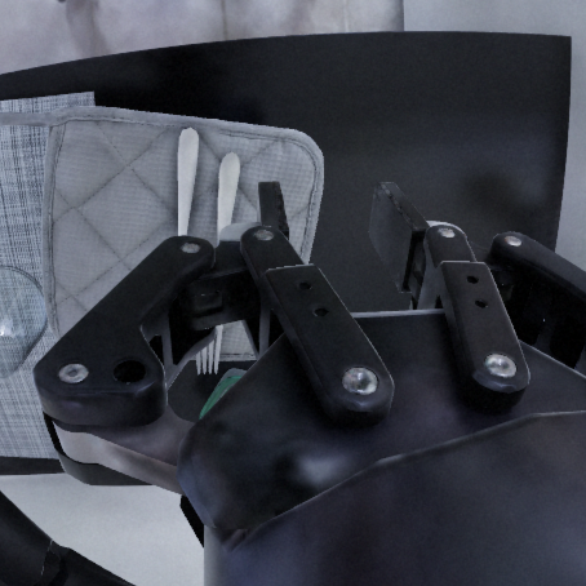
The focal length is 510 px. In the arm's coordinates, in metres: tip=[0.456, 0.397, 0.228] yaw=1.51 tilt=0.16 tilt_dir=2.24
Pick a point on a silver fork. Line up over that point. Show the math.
Silver fork: at (226, 164)
Going straight down, the gripper lands at: (224, 103)
Offset right in the image ~ -0.013 m
Offset up in the image ~ -0.030 m
Image right, in the arm's axes = (cos(yaw), sin(yaw)) = (cos(1.51), sin(1.51)) = (0.061, 0.998)
Image up, in the arm's axes = (-sin(yaw), cos(yaw)) = (-0.998, 0.061)
Move = offset right * image right + offset up * image up = -0.013 * (0.061, 0.998) + (-0.030) * (-0.998, 0.061) = (0.029, -0.015) m
Goal = tip + move = (0.456, 0.397) + (0.029, -0.015) = (0.485, 0.382) m
Distance to move = sqrt(0.029**2 + (-0.015)**2) = 0.033 m
Lined up to begin with (within 0.02 m)? 0.033 >= 0.02, so no
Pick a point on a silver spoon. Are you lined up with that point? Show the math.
Silver spoon: at (185, 187)
Going straight down, the gripper lands at: (224, 103)
Offset right in the image ~ -0.042 m
Offset up in the image ~ -0.044 m
Image right, in the arm's axes = (cos(yaw), sin(yaw)) = (cos(1.51), sin(1.51)) = (0.061, 0.998)
Image up, in the arm's axes = (-sin(yaw), cos(yaw)) = (-0.998, 0.061)
Move = offset right * image right + offset up * image up = -0.042 * (0.061, 0.998) + (-0.044) * (-0.998, 0.061) = (0.041, -0.045) m
Goal = tip + move = (0.456, 0.397) + (0.041, -0.045) = (0.497, 0.352) m
Distance to move = sqrt(0.041**2 + (-0.045)**2) = 0.061 m
Lined up (within 0.02 m)? 0.061 >= 0.02, so no
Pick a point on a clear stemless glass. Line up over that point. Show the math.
Clear stemless glass: at (1, 306)
Going straight down, the gripper lands at: (224, 103)
Offset right in the image ~ -0.208 m
Offset up in the image ~ -0.153 m
Image right, in the arm's axes = (cos(yaw), sin(yaw)) = (cos(1.51), sin(1.51)) = (0.061, 0.998)
Image up, in the arm's axes = (-sin(yaw), cos(yaw)) = (-0.998, 0.061)
Move = offset right * image right + offset up * image up = -0.208 * (0.061, 0.998) + (-0.153) * (-0.998, 0.061) = (0.140, -0.217) m
Goal = tip + move = (0.456, 0.397) + (0.140, -0.217) = (0.596, 0.180) m
Distance to move = sqrt(0.140**2 + (-0.217)**2) = 0.258 m
Lined up to begin with (within 0.02 m)? 0.258 >= 0.02, so no
